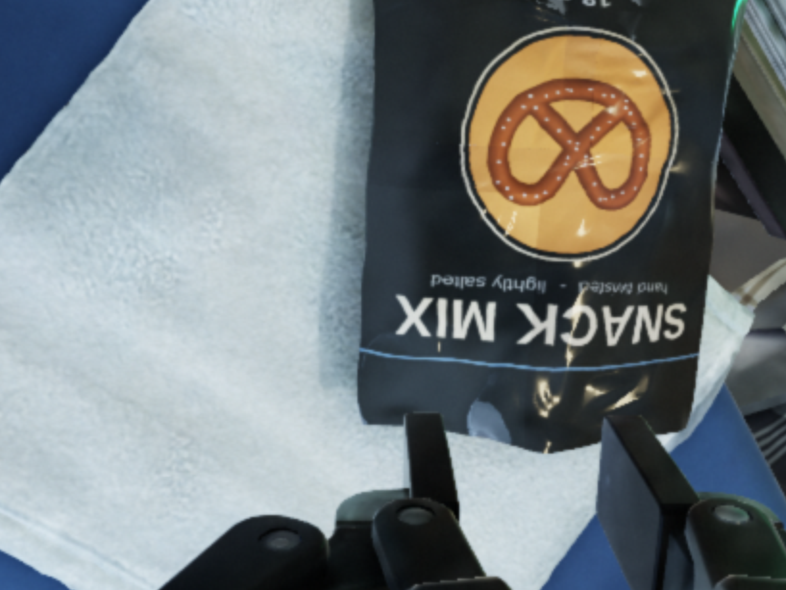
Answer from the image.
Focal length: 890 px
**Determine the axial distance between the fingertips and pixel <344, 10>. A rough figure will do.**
The approach-axis offset between the TCP and pixel <344, 10> is 13 cm.

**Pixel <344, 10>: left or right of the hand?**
Relative to the end effector, pixel <344, 10> falls on the left.

